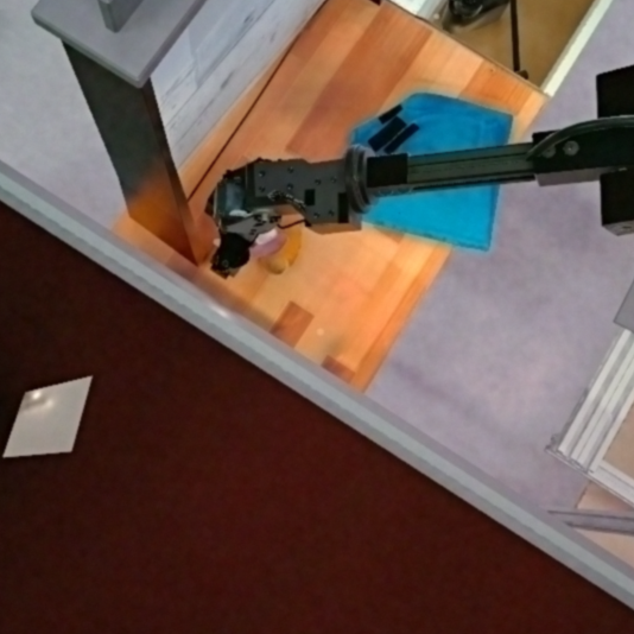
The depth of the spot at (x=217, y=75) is 29.1 in.
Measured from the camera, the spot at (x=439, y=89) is 34.1 in away.
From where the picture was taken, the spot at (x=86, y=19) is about 18.3 in away.
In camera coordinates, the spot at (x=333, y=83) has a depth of 33.8 in.
